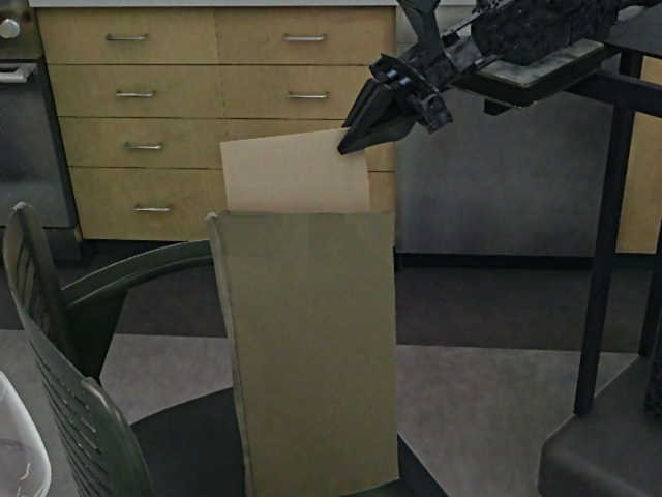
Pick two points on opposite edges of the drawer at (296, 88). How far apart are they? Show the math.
Real span ~ 15.1 cm
Opposite edges: (296, 64), (296, 119)
Span in pixels = 119 - 64 = 55 px
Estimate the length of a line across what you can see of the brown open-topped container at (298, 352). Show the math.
Real span ~ 19.9 cm
Opposite edges: (229, 354), (395, 351)
Span in pixels = sqrt((395 - 229)**2 + (354 - 351)**2) = 166 px
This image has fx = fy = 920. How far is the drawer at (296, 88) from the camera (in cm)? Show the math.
Distance from the camera = focal length * real span / span in pixels = 920 * 15.1 / 55 = 252.6 cm
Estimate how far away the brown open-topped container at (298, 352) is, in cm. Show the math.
Distance from the camera = focal length * real span / span in pixels = 920 * 19.9 / 166 = 110.3 cm
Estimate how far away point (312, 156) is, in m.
1.003
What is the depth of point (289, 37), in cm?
232.5
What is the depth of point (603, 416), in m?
1.860
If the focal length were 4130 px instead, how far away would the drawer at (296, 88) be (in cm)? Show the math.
Distance from the camera = focal length * real span / span in pixels = 4130 * 15.1 / 55 = 1133.9 cm
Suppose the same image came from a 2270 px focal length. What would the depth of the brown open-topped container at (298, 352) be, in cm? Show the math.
Distance from the camera = focal length * real span / span in pixels = 2270 * 19.9 / 166 = 272.1 cm
